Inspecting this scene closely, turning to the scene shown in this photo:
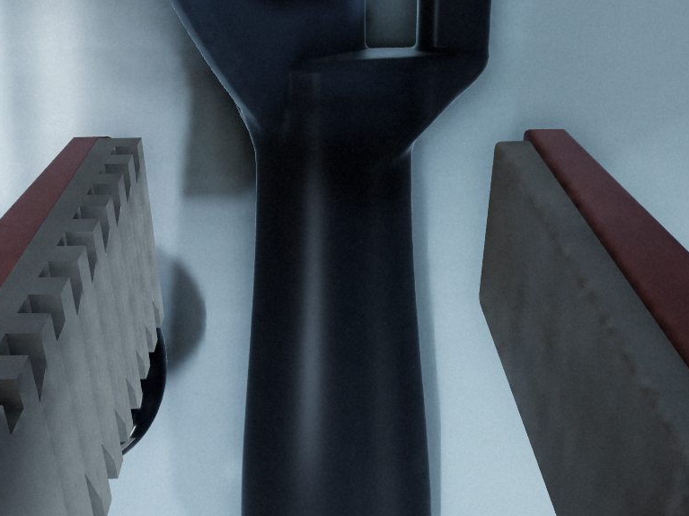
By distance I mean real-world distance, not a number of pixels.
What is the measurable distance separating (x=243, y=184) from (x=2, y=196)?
0.099 ft

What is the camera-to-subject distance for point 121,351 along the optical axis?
6.3cm

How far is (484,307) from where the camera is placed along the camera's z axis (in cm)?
7.7

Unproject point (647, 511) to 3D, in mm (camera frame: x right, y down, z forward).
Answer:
(16, 13, 41)

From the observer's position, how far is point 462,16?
80 millimetres

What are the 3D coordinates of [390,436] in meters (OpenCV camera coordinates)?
(0.006, 0.022, 0.095)

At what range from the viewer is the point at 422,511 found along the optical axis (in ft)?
0.34

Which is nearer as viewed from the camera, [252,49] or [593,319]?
[593,319]

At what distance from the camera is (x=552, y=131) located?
0.07 metres

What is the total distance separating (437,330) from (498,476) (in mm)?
26

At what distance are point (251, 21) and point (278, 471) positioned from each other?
0.179 feet

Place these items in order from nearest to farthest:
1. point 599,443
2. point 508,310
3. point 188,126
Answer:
point 599,443 → point 508,310 → point 188,126

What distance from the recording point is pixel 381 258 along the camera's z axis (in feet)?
0.28

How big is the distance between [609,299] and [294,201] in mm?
43

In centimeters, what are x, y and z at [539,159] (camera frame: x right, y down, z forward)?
(1.7, -0.9, 6.6)

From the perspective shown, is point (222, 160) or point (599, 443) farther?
point (222, 160)

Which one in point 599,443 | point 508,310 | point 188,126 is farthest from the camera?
point 188,126

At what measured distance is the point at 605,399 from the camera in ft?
0.15

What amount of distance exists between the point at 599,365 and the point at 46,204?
41 mm

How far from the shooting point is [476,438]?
11.0cm

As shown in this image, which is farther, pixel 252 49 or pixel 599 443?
pixel 252 49

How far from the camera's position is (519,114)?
9.1cm
